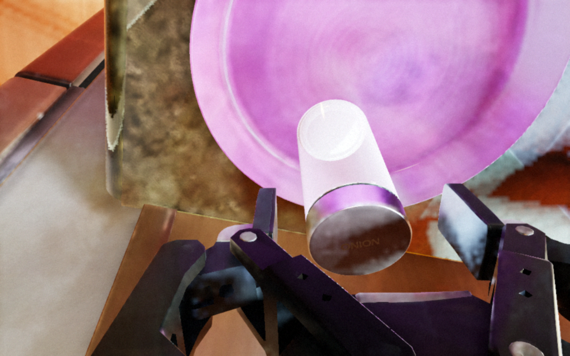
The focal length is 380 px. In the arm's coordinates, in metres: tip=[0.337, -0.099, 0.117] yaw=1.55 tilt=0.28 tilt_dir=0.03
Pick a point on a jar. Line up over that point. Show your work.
Jar: pixel (326, 166)
Where the gripper would land: (332, 120)
Error right in the picture: about -0.011 m
Error up in the picture: about 0.011 m (as if seen from straight overhead; perspective puts the point's pixel below the landing spot)
Picture right, in the arm's axes = (cos(yaw), sin(yaw)) = (cos(1.55), sin(1.55)) = (0.021, 1.000)
Picture up, in the arm's axes = (-sin(yaw), cos(yaw)) = (-1.000, 0.021)
Move = error right * picture right + error up * picture up = -0.011 * (0.021, 1.000) + 0.011 * (-1.000, 0.021) = (-0.011, -0.011) m
New position = tip + move = (0.337, -0.099) + (-0.011, -0.011) = (0.326, -0.110) m
Length of the move = sqrt((-0.011)^2 + (-0.011)^2) = 0.016 m
Already lined up (within 0.02 m)? 0.016 < 0.02, so yes
